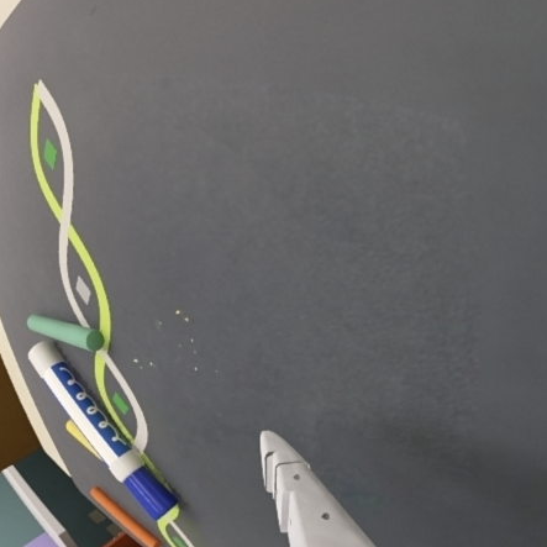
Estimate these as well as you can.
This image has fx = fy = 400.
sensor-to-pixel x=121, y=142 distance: 0.109 meters
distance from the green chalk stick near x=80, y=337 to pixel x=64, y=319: 0.036 meters
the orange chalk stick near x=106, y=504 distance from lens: 0.257 meters
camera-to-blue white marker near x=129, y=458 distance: 0.176 meters
